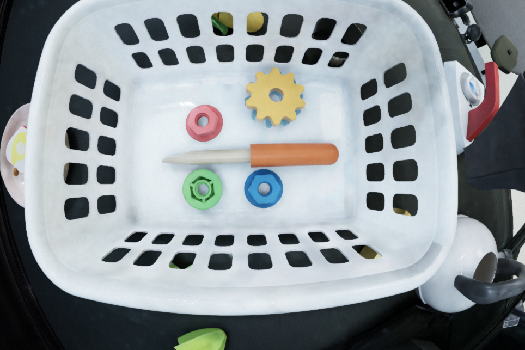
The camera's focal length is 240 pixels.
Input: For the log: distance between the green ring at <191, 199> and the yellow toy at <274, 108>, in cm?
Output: 10.4 cm
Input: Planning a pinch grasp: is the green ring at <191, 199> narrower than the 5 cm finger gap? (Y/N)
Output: Y
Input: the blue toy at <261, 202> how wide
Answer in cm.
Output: 3.5 cm
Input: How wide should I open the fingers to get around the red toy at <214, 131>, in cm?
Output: 3.3 cm
